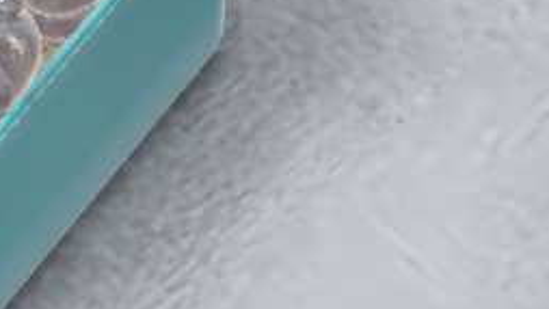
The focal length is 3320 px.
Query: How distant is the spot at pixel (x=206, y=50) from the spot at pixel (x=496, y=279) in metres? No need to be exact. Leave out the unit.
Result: 0.3
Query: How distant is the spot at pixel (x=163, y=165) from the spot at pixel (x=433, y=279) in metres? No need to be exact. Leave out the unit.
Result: 0.2
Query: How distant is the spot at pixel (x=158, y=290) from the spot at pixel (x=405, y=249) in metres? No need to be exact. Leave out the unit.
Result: 0.2
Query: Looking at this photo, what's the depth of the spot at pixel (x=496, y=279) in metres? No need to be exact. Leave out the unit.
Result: 2.3
